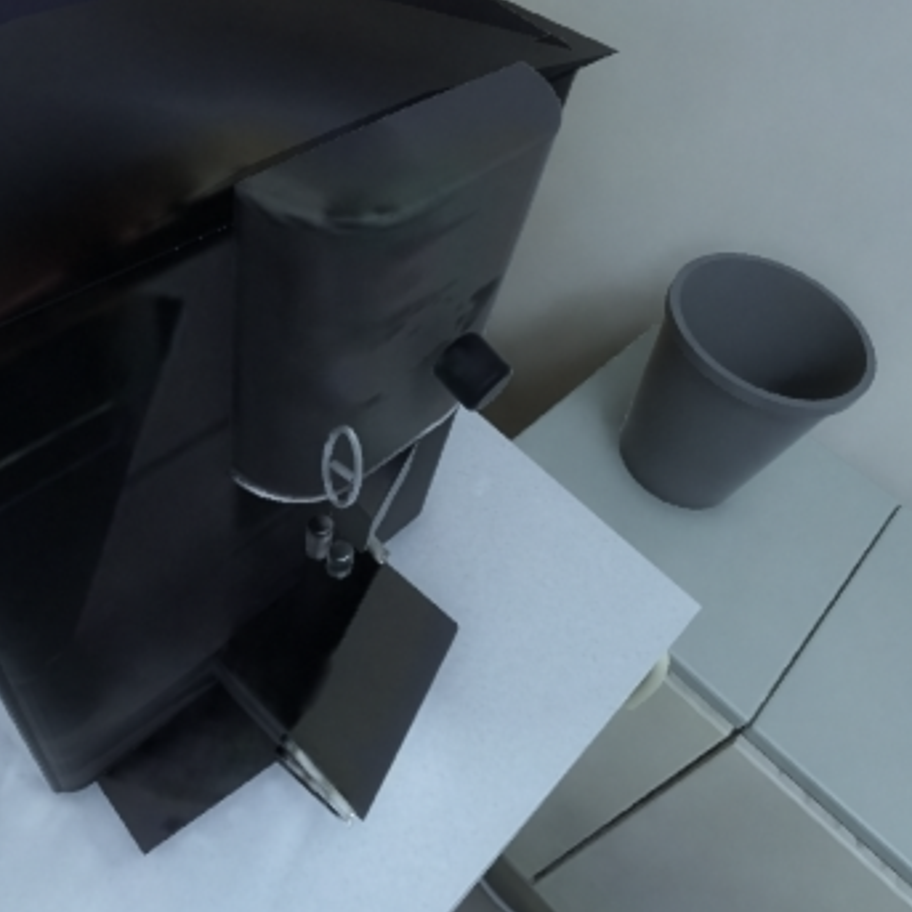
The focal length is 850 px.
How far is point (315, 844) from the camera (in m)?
0.44
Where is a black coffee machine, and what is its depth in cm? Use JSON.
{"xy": [235, 352], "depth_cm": 27.2}
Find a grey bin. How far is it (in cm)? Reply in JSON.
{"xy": [697, 421], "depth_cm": 75.2}
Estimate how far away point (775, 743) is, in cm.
71.8
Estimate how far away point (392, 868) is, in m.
0.44
